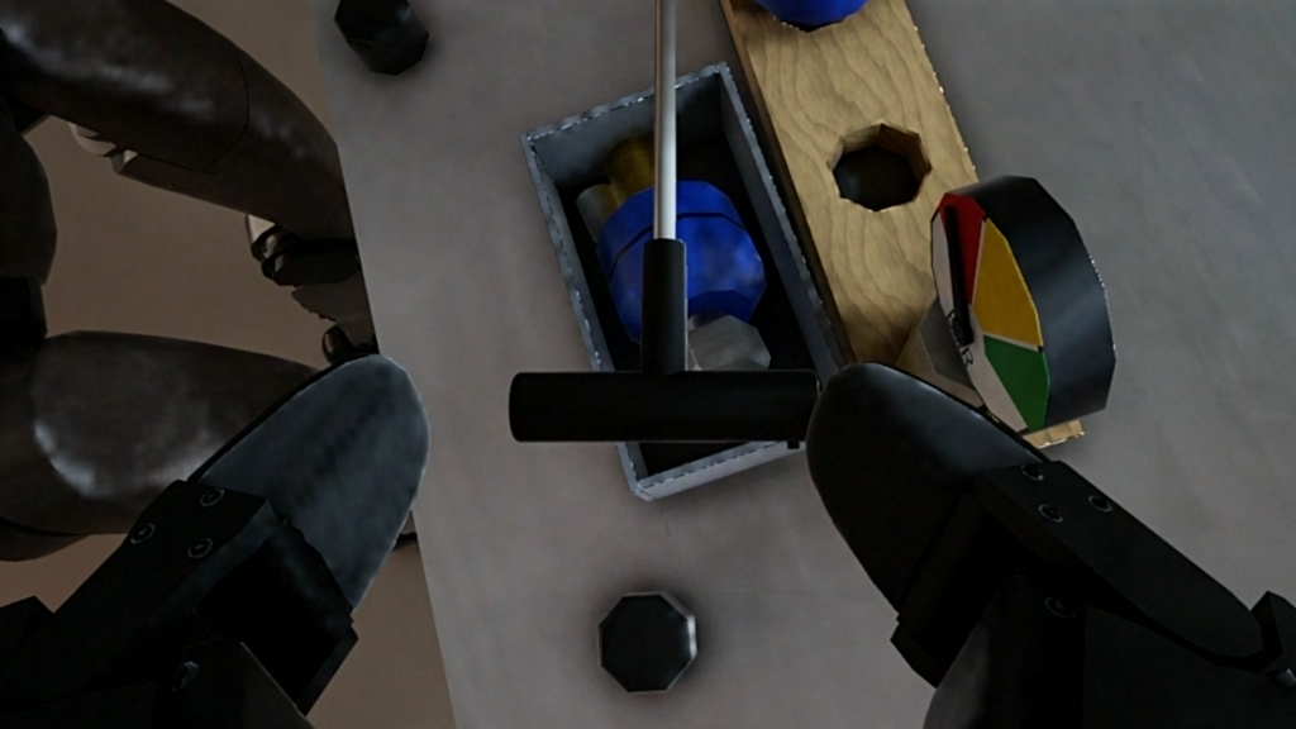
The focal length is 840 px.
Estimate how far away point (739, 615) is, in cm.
26.7
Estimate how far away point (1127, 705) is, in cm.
6.4
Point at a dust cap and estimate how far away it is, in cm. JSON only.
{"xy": [403, 32], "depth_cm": 31.1}
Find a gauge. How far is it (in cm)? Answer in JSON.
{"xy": [994, 266], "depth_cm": 18.5}
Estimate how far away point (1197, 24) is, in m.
0.292
